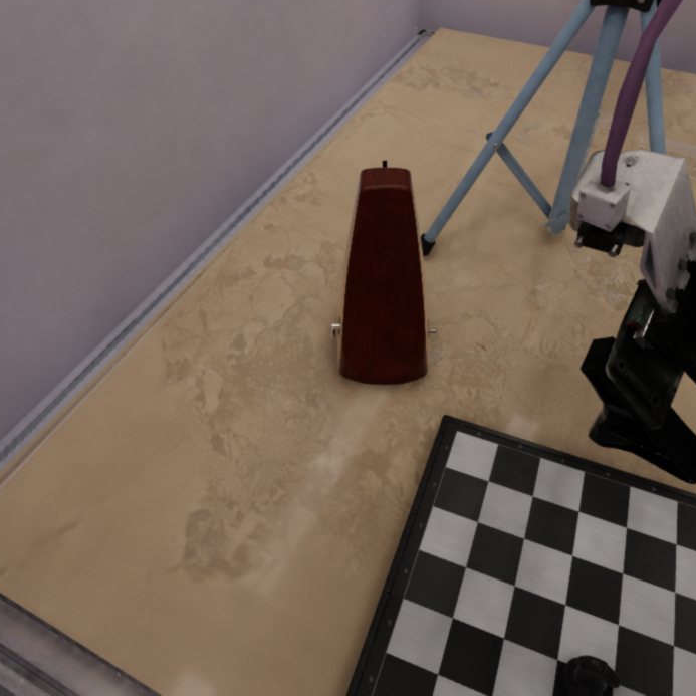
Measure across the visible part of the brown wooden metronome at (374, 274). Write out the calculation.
Physical size ≈ 7.5 cm
Opposite edges: (341, 280), (424, 266)
Size in pixels = √((424 - 341)² + (280 - 266)²) = 84 px
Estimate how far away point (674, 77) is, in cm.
97.3
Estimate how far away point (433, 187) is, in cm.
76.4
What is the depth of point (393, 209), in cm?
44.0
